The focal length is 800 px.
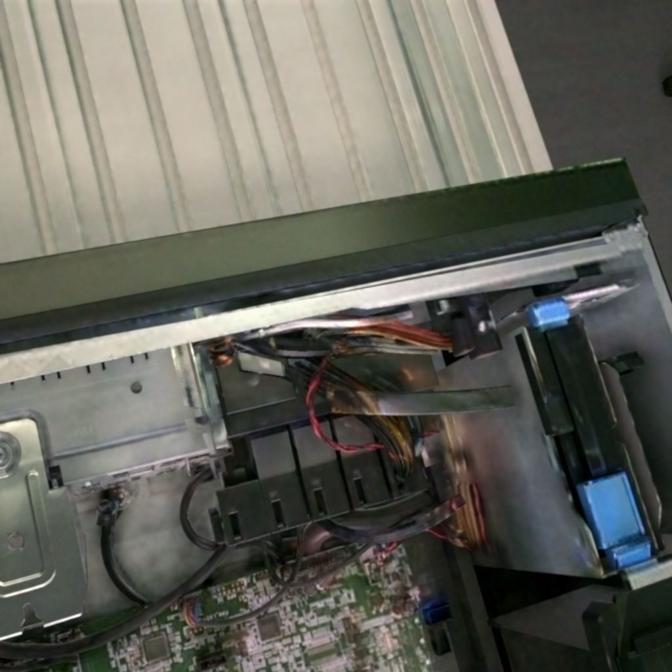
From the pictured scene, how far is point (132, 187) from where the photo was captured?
19.15 inches

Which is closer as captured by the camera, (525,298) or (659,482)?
(659,482)

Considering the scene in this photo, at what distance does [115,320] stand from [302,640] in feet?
0.730

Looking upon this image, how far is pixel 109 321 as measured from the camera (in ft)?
0.950

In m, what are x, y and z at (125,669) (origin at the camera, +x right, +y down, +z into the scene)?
(-0.106, 0.168, 0.400)

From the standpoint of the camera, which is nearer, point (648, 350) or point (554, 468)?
point (554, 468)

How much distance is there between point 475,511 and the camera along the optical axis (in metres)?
0.420

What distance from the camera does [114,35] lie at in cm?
50.8

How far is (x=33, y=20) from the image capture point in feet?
1.640

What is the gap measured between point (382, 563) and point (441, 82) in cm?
33.5

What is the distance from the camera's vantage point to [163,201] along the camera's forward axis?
48.9 cm

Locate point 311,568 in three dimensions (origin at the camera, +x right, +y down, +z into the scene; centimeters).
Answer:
(-1.3, 12.4, 42.4)

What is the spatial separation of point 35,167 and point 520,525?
34.8 centimetres

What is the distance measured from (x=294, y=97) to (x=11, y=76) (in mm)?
177

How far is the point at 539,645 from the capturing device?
1.196 ft

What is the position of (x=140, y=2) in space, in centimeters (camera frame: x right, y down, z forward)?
(-12.7, -21.6, 51.8)

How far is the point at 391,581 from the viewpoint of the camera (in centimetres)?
44.0

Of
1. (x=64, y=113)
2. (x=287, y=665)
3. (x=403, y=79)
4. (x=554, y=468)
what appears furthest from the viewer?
(x=403, y=79)

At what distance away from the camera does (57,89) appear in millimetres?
490

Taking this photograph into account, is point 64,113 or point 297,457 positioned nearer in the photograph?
point 297,457

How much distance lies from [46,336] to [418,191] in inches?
12.50

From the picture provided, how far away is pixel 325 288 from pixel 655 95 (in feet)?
5.174

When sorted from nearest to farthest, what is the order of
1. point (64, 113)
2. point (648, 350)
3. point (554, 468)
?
1. point (554, 468)
2. point (648, 350)
3. point (64, 113)
